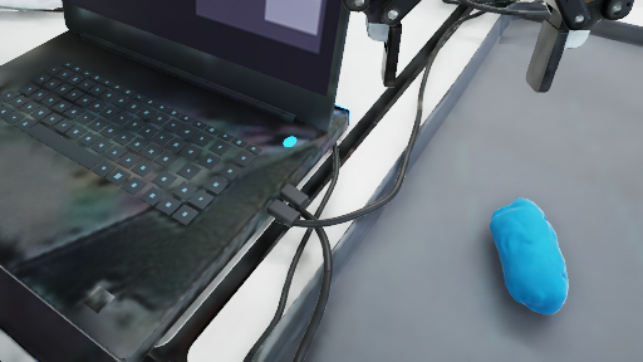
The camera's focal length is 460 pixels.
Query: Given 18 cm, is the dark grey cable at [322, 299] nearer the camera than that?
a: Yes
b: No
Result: b
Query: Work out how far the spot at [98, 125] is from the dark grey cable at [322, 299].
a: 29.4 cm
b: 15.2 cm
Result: a
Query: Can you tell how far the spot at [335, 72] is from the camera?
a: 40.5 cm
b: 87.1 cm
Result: a
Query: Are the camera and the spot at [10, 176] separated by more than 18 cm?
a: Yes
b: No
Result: a
